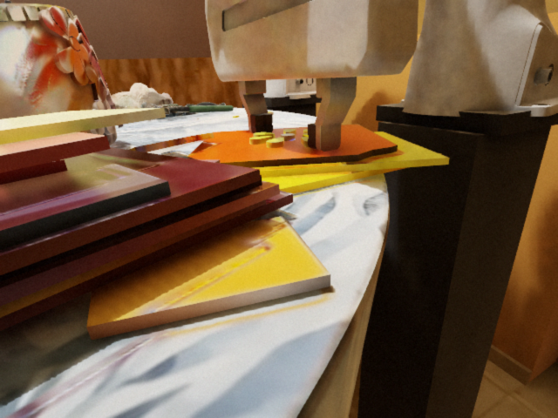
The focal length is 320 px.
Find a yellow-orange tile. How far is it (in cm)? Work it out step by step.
Pixel: (163, 292)
Endpoints: (90, 299), (310, 249)
Apparent span = sqrt((310 - 90)^2 + (299 - 249)^2) = 226 px
Real span ≈ 7.0 cm
Depth = focal length * real span / apparent span = 320 * 7.0 / 226 = 9.9 cm
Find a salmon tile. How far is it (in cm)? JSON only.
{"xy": [33, 148], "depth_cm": 9.3}
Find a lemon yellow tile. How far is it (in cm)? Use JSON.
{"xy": [407, 157], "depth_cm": 20.9}
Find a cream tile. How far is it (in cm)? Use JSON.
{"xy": [126, 116], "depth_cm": 13.9}
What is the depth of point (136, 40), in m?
1.219
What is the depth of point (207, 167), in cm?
13.3
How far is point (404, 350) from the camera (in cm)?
49.2
